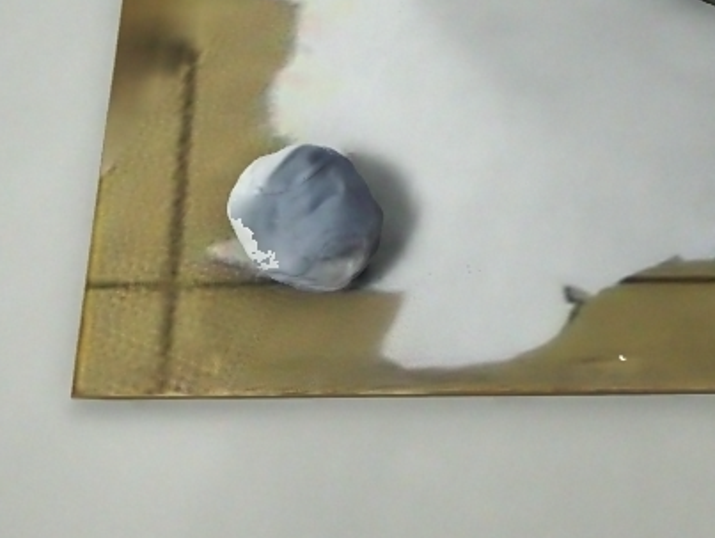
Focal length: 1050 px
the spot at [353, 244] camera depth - 8.9 in
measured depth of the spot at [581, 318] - 9.1 in
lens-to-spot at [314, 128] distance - 10.1 in
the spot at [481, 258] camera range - 9.4 in
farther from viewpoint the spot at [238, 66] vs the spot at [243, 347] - The spot at [238, 66]
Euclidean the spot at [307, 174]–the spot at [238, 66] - 2.1 in
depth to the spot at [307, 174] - 9.0 in
